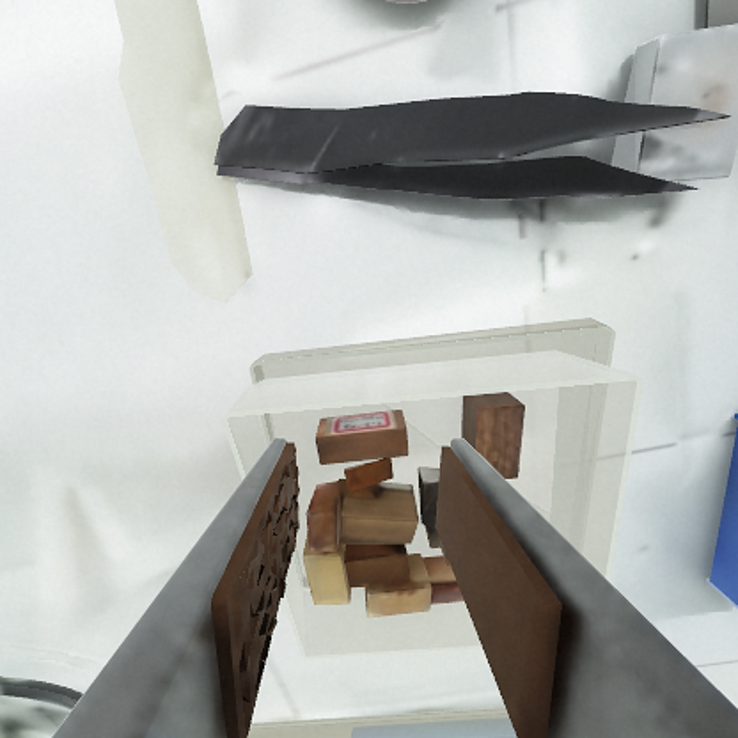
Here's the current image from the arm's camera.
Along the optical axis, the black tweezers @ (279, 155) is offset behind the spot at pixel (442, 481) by 0.9 inches.
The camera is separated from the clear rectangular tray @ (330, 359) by 4.9 inches.
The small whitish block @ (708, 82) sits 3.7 inches from the camera.
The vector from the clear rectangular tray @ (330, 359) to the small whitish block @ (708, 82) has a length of 5.0 inches.
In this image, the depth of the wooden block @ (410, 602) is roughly 5.3 inches.
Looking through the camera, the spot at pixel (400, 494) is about 5.2 inches away.
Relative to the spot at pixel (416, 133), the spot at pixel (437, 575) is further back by 1.6 inches.
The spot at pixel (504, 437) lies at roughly 4.5 inches from the camera.
